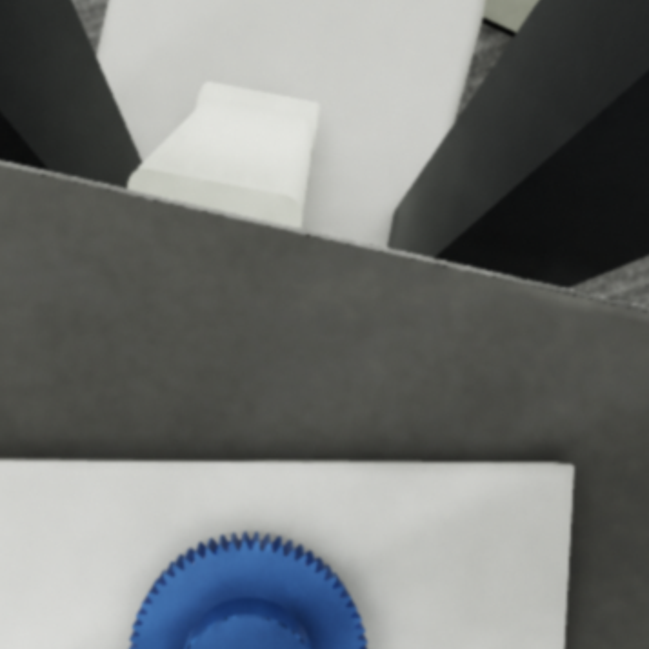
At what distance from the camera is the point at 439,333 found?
13.7 centimetres

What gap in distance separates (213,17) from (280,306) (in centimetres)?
73.5

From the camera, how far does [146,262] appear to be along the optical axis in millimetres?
127

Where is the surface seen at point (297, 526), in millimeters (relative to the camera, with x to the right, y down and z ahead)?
(-9, 57, 112)

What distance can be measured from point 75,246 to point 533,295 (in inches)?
5.10

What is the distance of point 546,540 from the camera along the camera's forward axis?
0.403 feet

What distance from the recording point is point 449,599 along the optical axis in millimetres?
115

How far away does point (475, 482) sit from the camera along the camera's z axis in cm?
12.3

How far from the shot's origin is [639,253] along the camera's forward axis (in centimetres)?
42.5

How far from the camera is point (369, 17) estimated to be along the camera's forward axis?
77.2 centimetres

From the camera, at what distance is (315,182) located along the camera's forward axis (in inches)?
27.96

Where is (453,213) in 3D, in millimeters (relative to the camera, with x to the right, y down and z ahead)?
(103, -79, 464)

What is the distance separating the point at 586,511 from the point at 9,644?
0.170 metres
